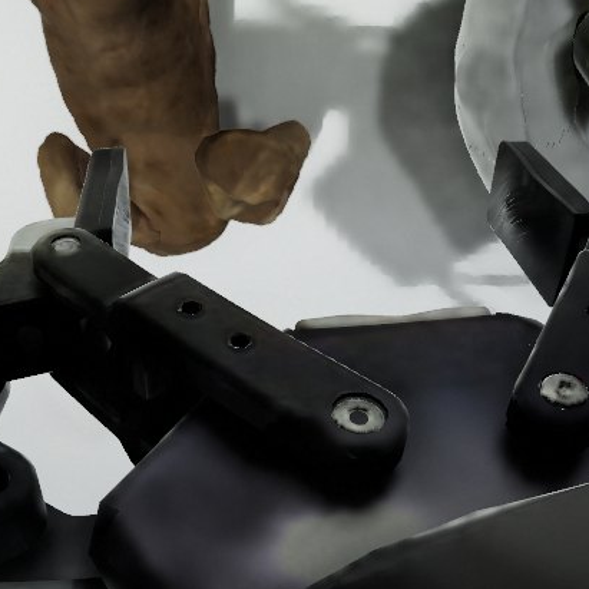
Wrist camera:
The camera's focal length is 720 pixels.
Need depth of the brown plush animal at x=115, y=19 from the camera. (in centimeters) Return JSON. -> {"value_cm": 17.0}
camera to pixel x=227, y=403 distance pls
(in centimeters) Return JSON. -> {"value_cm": 8.5}
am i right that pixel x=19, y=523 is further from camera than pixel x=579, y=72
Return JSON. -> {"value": false}
